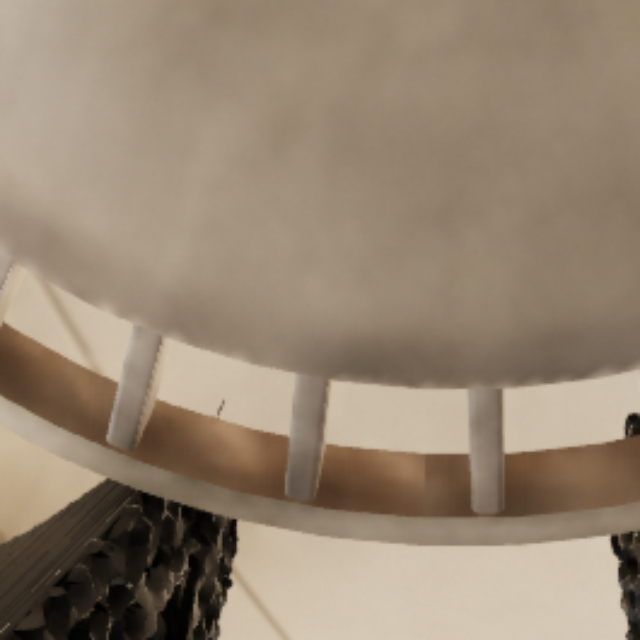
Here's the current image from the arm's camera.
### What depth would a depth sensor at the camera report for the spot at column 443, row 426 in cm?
~18.4 cm

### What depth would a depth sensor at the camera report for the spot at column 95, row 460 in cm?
~7.0 cm

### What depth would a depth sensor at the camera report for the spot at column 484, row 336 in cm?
~5.5 cm

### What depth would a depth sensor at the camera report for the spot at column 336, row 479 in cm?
~7.1 cm

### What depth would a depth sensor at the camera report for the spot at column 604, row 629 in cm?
~22.7 cm

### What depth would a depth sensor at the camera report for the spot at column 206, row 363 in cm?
~18.4 cm

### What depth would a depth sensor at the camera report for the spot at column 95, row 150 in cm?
~5.1 cm

